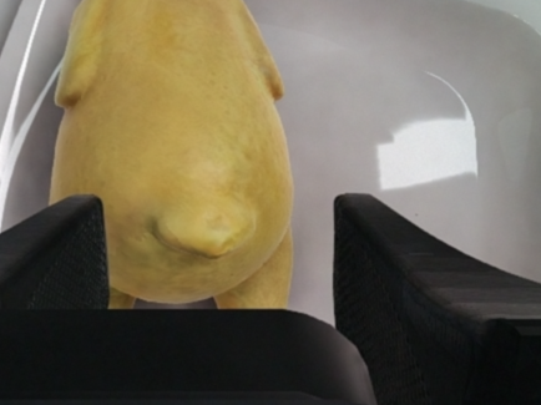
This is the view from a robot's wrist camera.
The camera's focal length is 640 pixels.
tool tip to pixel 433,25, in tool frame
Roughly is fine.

right: 9 centimetres, then up: 1 centimetre, then forward: 18 centimetres

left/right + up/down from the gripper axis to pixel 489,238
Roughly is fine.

right: 11 centimetres, then down: 7 centimetres

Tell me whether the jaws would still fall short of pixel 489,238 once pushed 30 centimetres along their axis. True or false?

false

